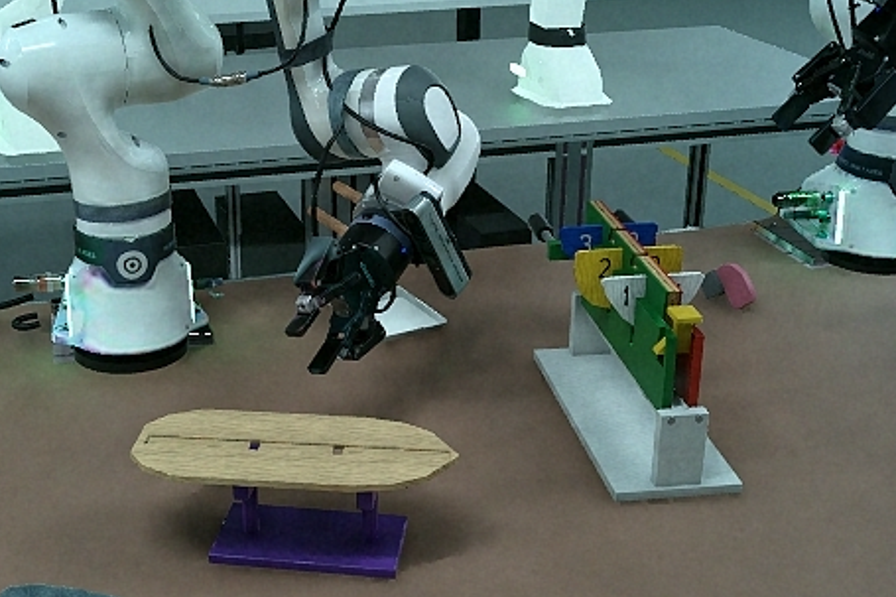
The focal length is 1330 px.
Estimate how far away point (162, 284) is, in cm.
155.5
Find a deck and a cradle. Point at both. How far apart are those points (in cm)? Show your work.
Deck: pixel (186, 460), depth: about 118.1 cm
Cradle: pixel (256, 532), depth: about 123.2 cm
Offset across the image: about 9.5 cm
Depth offset = 123.2 - 118.1 = 5.1 cm
Distance = sqrt(offset across the image^2 + depth offset^2) = sqrt(9.5^2 + 5.1^2) = 10.8 cm
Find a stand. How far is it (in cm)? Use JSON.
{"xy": [605, 373], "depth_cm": 153.8}
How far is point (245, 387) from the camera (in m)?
1.534
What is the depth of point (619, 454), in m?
1.364
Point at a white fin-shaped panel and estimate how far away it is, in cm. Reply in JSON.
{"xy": [625, 286], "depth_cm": 134.6}
